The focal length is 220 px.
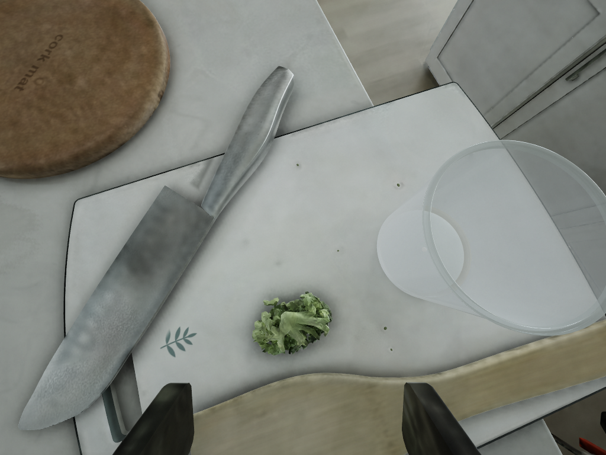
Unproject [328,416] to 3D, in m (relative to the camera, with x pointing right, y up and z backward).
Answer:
(0.013, -0.098, -0.113)

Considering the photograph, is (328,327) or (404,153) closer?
(328,327)

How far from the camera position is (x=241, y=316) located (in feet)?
0.425

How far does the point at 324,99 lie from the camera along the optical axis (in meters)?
0.173

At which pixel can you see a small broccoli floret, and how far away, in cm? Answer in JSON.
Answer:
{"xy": [302, 316], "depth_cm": 10.6}

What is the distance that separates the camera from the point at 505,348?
0.127 m

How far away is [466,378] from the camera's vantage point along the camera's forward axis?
11.7 cm

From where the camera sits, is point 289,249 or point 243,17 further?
point 243,17

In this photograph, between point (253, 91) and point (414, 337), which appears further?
point (253, 91)

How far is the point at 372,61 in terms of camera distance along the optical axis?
4.409 feet

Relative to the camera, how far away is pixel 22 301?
13.8 cm

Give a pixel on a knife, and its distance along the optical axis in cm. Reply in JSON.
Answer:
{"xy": [145, 287], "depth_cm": 12.8}

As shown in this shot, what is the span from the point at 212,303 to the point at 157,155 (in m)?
0.116

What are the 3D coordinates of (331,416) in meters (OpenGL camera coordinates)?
(0.015, -0.098, -0.113)

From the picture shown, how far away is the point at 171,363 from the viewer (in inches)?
4.87

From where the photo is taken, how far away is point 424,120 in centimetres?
16.0

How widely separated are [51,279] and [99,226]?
47 millimetres

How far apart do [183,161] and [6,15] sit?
196 mm

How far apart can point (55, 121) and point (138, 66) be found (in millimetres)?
70

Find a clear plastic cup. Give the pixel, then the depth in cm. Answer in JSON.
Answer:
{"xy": [489, 259], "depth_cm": 12.3}
